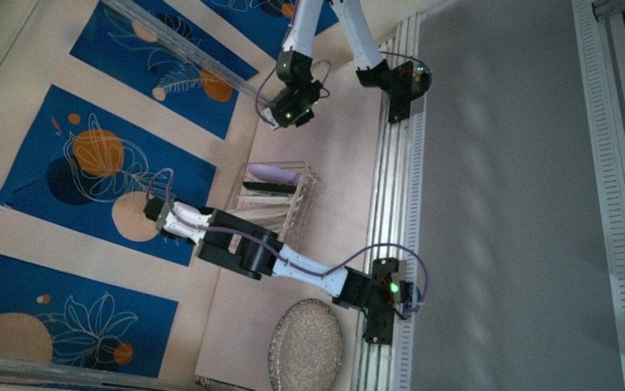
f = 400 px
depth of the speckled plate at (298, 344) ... 42.9in
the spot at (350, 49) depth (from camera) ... 59.3in
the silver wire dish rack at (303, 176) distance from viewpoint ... 47.5in
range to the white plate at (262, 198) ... 47.0in
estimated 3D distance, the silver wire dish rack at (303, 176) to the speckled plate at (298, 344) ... 18.8in
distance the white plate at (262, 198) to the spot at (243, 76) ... 30.7in
